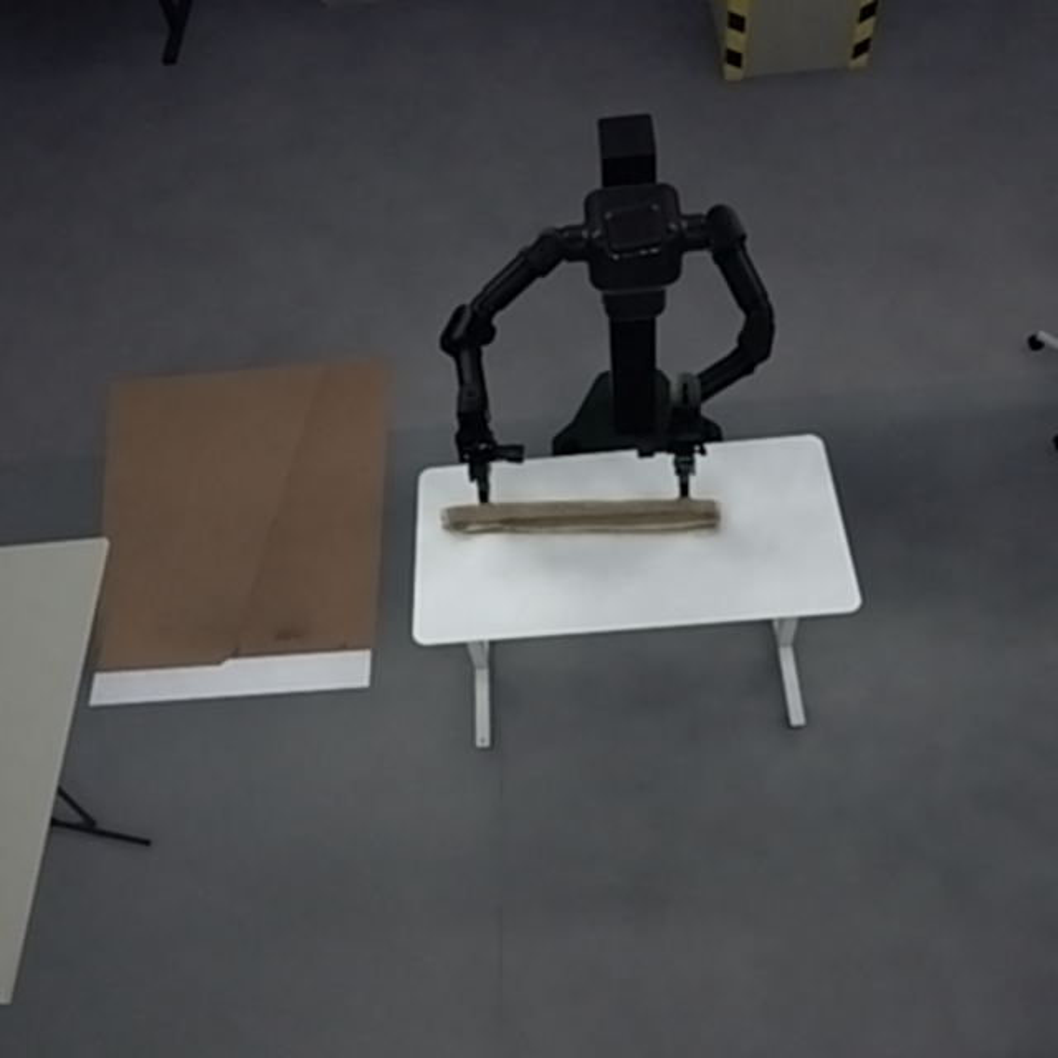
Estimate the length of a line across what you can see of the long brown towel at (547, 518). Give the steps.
Real size ≈ 78.1 cm
Edges: (443, 521), (720, 514)
Apparent size = sqrt((720 - 443)^2 + (521 - 514)^2) = 277 px
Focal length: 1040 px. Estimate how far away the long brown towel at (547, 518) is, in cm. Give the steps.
Distance from the camera = focal length * real size / apparent size = 1040 * 78.1 / 277 = 293.2 cm
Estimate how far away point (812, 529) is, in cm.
286.7
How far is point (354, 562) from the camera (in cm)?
389.3
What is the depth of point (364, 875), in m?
3.255
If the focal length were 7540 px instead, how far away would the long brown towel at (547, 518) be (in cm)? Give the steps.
Distance from the camera = focal length * real size / apparent size = 7540 * 78.1 / 277 = 2125.9 cm
